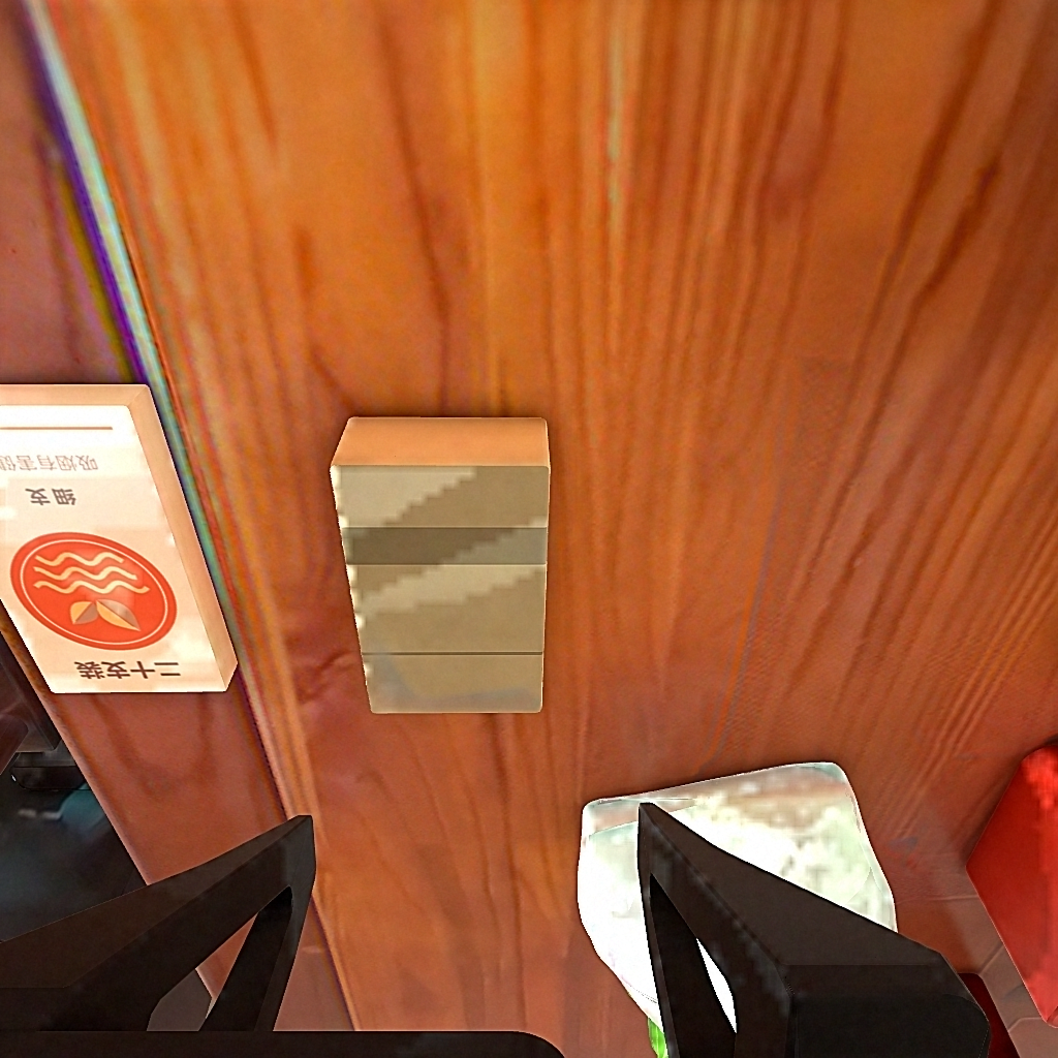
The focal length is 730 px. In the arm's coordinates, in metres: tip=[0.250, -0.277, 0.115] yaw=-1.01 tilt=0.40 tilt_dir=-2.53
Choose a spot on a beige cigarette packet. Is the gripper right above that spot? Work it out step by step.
Beige cigarette packet: pixel (444, 635)
Where the gripper would land: (485, 628)
Error right in the image ≈ -0.011 m
Error up in the image ≈ -0.003 m
Image right, in the arm's axes = (cos(yaw), sin(yaw)) = (cos(-1.01), sin(-1.01)) = (0.532, -0.847)
Image up, in the arm's axes = (-sin(yaw), cos(yaw)) = (0.847, 0.532)
Move = error right × image right + error up × image up = -0.011 × (0.532, -0.847) + (-0.003) × (0.847, 0.532) = (-0.008, 0.008) m
Target = tip + move = (0.250, -0.277) + (-0.008, 0.008) = (0.242, -0.269) m
Distance to move = √((-0.008)² + 0.008²) = 0.011 m
Lined up (within 0.02 m)? 0.011 < 0.02, so yes
